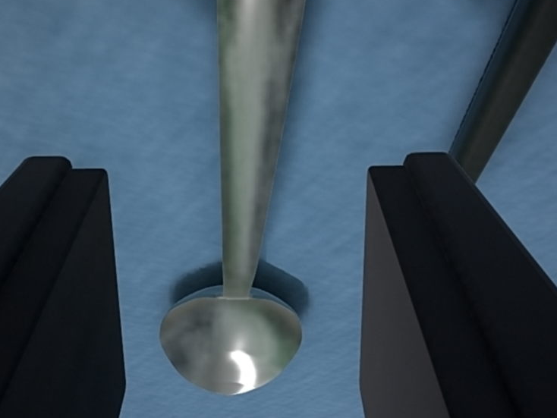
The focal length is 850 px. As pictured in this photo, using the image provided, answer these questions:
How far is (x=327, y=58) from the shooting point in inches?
3.91

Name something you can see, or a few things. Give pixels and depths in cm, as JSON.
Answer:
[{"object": "silver spoon", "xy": [261, 10], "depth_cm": 7.5}]

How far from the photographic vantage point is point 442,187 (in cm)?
6.4

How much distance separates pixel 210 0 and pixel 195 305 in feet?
0.258

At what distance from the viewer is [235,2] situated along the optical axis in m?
0.074

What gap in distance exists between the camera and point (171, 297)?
0.161 m

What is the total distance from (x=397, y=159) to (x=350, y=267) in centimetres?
3.5

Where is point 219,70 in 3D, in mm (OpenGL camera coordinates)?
(-6, 13, -82)

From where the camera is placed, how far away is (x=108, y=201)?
2.79 inches

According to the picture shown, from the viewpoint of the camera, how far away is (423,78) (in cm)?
10.3

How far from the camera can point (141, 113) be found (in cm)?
10.9

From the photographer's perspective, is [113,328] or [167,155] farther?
[167,155]

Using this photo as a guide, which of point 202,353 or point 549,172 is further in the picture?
point 202,353

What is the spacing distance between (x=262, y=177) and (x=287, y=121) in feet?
0.055

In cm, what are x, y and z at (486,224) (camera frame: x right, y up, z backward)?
(1.4, -0.1, -5.8)

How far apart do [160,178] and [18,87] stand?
26 mm

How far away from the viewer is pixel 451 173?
6.7cm

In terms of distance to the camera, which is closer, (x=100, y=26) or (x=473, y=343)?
(x=473, y=343)
